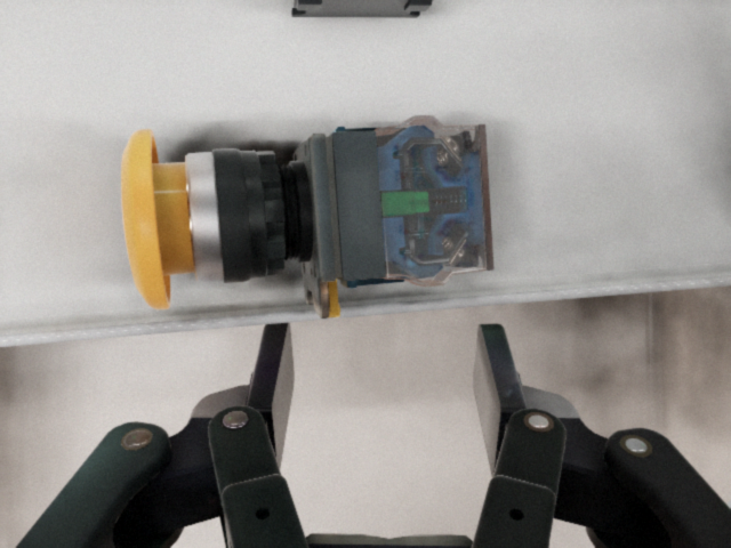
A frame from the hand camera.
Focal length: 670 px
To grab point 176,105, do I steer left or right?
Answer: left
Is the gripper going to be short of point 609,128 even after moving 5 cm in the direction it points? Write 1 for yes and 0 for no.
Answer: 0
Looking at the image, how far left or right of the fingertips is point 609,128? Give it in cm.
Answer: 6.3 right
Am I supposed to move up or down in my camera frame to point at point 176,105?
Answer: up
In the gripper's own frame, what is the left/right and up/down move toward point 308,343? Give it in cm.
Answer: 2.4 left, 3.2 down
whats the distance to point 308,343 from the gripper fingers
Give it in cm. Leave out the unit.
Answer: 6.1
